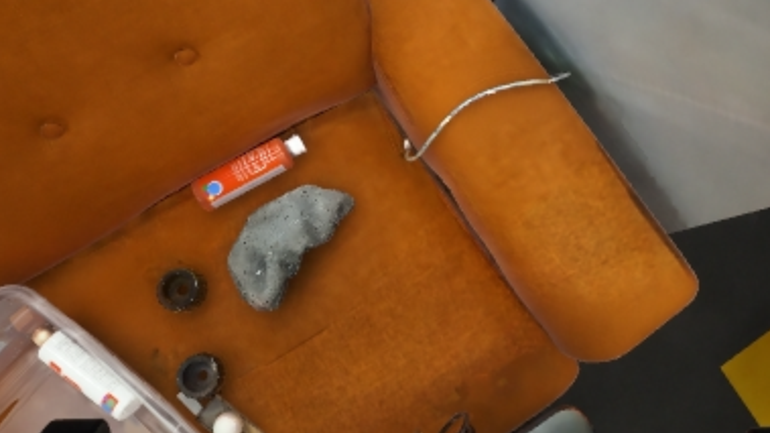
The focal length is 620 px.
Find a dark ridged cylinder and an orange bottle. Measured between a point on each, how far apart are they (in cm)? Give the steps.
Dark ridged cylinder: at (167, 299), depth ≈ 85.4 cm
Orange bottle: at (222, 179), depth ≈ 87.6 cm
Gap in the image plane ≈ 17.8 cm
Depth gap = 87.6 − 85.4 = 2.2 cm
Straight-line distance = √(gap in the image plane² + depth gap²) = √(17.8² + 2.2²) = 17.9 cm
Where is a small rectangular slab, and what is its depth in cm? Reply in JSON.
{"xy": [216, 403], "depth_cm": 84.5}
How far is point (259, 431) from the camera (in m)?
0.831
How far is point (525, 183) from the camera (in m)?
0.800
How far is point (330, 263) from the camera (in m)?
0.895
